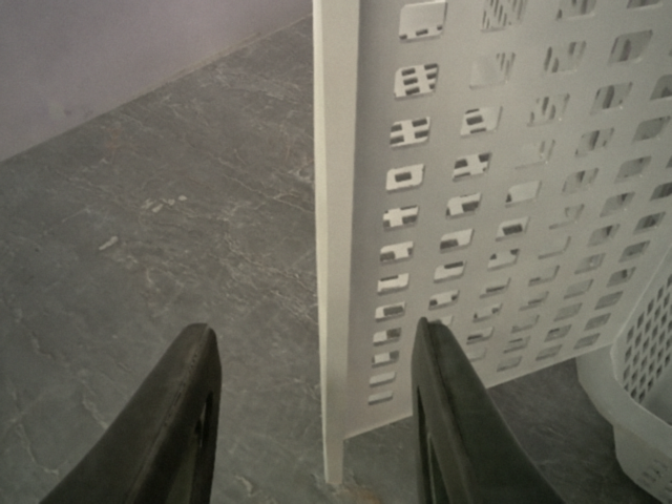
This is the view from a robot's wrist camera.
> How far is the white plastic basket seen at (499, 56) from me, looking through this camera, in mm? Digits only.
323
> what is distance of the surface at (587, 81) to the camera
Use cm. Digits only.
11.3
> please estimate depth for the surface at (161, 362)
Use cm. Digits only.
9.3
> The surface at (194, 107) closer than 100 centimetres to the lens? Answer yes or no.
yes
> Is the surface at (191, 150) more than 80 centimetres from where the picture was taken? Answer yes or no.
no
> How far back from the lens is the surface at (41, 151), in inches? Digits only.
21.9
